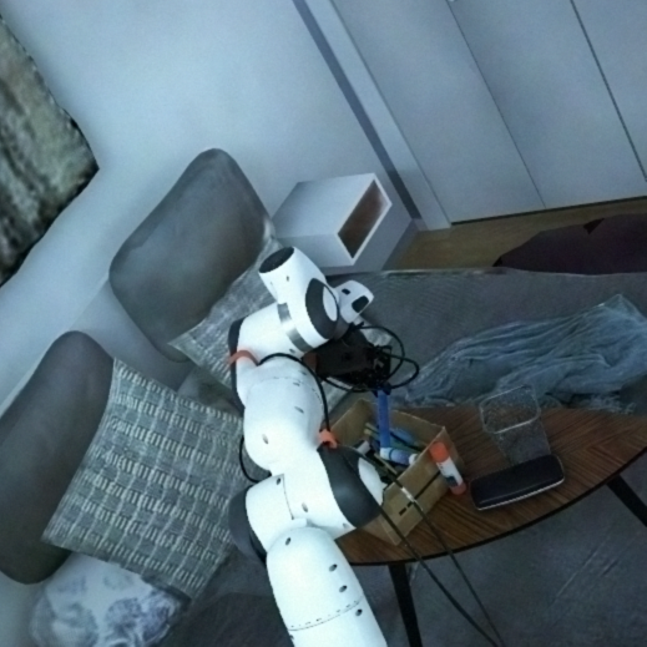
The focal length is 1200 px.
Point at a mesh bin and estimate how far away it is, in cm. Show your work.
Position in the image: (540, 445)
Opposite edges: (486, 434), (539, 417)
Span in pixels = √((539 - 486)² + (434 - 417)²) = 56 px
Physical span ≈ 9.2 cm
Distance = focal length × physical span / span in pixels = 1200 × 9.2 / 56 = 197.1 cm
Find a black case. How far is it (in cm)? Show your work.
Position in the image: (499, 494)
Opposite edges: (471, 497), (562, 466)
Span in pixels = √((562 - 471)² + (497 - 466)²) = 96 px
Physical span ≈ 15.9 cm
Distance = focal length × physical span / span in pixels = 1200 × 15.9 / 96 = 198.8 cm
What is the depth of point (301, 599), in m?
1.500
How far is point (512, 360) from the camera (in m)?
2.970
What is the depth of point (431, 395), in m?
3.025
